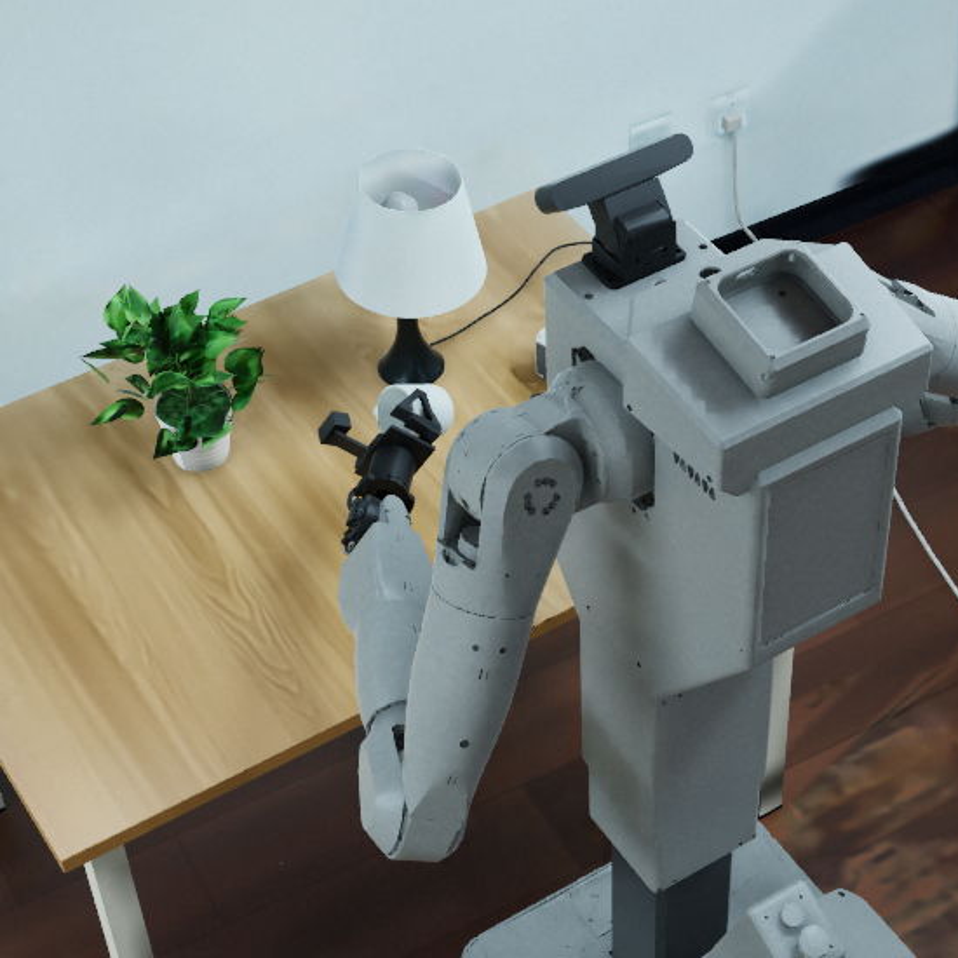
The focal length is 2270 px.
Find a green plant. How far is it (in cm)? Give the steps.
Position in the image: (201, 432)
Edge pixels: (106, 323), (246, 405)
Span in the image = √((246 − 106)² + (405 − 323)²) = 162 px
Real span ≈ 22.1 cm
Distance = focal length × real span / span in the image = 2270 × 22.1 / 162 = 309.7 cm
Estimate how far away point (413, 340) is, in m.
3.284
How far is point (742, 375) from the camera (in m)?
2.170
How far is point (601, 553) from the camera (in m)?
2.564
